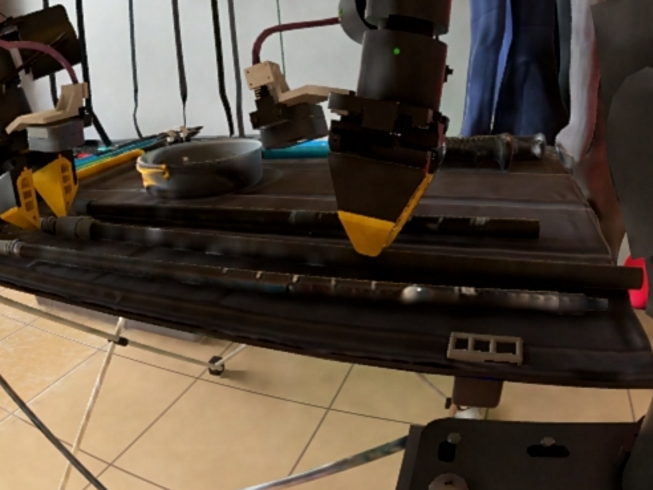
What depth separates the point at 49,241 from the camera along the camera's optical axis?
1.435 ft

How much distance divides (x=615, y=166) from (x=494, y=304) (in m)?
0.189

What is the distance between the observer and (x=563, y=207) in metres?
0.447

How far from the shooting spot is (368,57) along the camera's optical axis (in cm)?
30.0

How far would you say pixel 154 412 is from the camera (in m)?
0.928

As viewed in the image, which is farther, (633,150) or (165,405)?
(165,405)

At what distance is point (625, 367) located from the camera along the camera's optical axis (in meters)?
0.224

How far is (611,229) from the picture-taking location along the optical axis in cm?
71.2

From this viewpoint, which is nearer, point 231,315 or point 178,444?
point 231,315

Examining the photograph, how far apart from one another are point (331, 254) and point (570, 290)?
16.5cm

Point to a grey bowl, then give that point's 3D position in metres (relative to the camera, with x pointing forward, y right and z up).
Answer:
[159,174], at (0.520, -0.181, 0.076)

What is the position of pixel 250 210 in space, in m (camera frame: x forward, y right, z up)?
(0.441, -0.068, 0.031)

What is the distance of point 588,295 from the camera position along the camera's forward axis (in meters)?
0.294

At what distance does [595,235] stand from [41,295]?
446mm

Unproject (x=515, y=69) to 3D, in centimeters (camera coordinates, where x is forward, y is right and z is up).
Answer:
(68.6, 29.1, 25.1)

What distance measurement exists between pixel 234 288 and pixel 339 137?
122 millimetres

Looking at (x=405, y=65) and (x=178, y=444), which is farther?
(x=178, y=444)

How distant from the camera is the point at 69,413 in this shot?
35.53 inches
